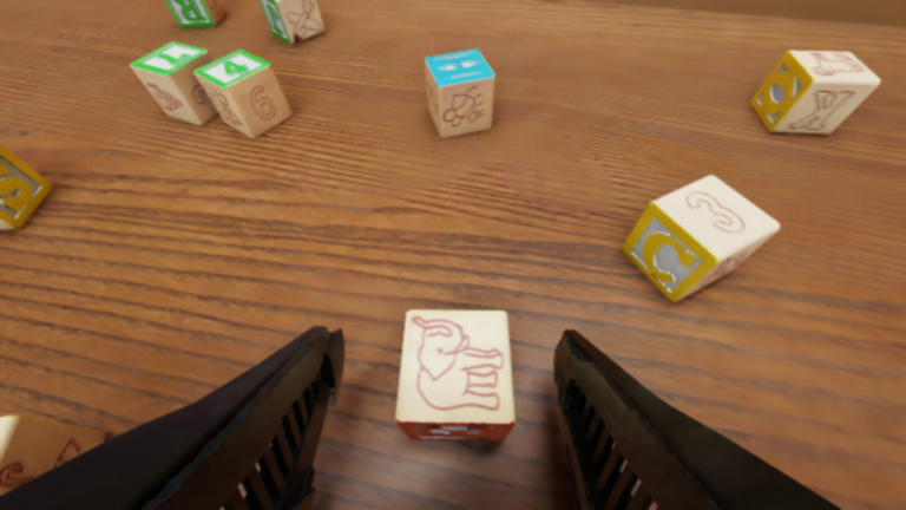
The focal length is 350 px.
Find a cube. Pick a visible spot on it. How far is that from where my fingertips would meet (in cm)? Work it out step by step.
Where the fingertips would meet: pixel (449, 344), depth ≈ 10.0 cm
Cube: pixel (477, 383), depth ≈ 9.0 cm
Ahead = object depth - fingertip depth = 9.0 - 10.0 = -1.0 cm
Right of the fingertips ≈ 0.7 cm
Down from the fingertips ≈ 0.7 cm
Straight-line distance = sqrt(ahead^2 + right^2 + down^2) = sqrt((-1.0)^2 + 0.7^2 + 0.7^2) = 1.4 cm
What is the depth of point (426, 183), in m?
0.175
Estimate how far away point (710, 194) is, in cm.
12.5
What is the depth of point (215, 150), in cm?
19.4
